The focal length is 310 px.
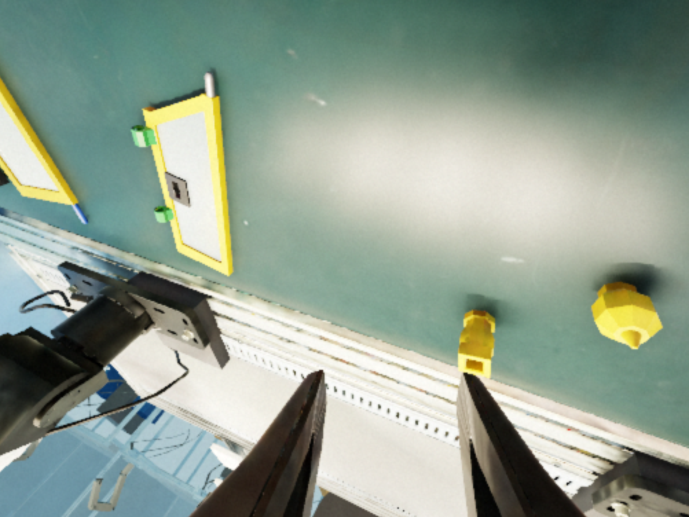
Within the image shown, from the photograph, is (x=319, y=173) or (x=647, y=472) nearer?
(x=319, y=173)

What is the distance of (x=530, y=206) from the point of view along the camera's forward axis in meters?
0.149

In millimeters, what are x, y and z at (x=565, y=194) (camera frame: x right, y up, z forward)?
(107, 31, 137)

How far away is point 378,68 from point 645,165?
0.405ft

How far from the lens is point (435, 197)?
16.9cm

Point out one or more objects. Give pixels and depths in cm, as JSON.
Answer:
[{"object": "baluster", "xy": [480, 348], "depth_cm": 18.9}, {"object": "finial", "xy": [615, 312], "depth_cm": 14.1}, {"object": "door leaf", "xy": [193, 190], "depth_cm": 24.9}]

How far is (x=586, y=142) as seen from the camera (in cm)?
12.0

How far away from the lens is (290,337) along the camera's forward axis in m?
0.358

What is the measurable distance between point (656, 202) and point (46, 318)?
2.844 ft

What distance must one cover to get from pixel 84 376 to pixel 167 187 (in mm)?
214

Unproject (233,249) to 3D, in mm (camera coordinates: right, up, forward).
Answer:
(-94, 11, 289)

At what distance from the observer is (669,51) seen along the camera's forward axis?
9.2 centimetres

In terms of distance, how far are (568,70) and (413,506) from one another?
67.7 cm

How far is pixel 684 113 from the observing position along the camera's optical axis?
10.0cm

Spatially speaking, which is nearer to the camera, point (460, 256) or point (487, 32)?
point (487, 32)

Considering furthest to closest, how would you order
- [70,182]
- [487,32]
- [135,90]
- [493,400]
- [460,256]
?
[70,182], [135,90], [460,256], [487,32], [493,400]

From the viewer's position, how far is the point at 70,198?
0.341 m

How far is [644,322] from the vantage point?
0.135 meters
